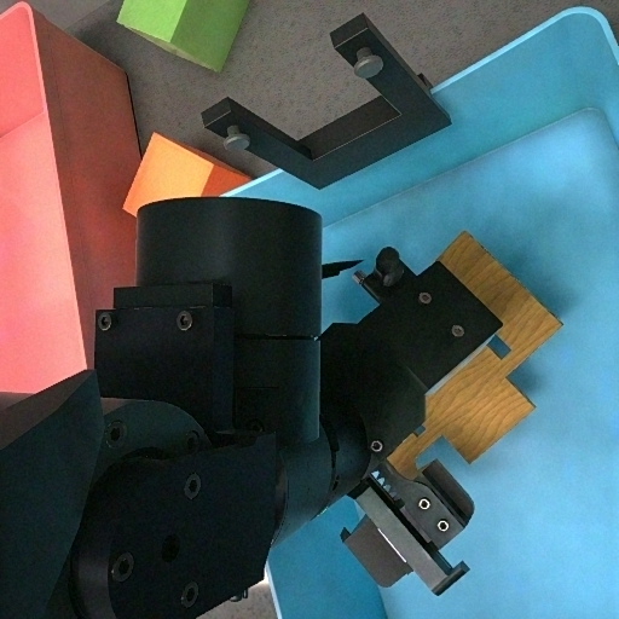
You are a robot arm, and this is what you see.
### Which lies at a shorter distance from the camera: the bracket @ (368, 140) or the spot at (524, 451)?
The bracket @ (368, 140)

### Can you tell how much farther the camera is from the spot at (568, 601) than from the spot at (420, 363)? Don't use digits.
One hundred millimetres

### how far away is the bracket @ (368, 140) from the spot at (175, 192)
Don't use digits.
One hundred seventy-one millimetres

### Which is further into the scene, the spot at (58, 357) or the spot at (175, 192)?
The spot at (58, 357)

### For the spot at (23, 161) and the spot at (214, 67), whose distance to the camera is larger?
The spot at (23, 161)

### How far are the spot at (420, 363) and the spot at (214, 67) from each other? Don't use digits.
Three hundred thirty-nine millimetres

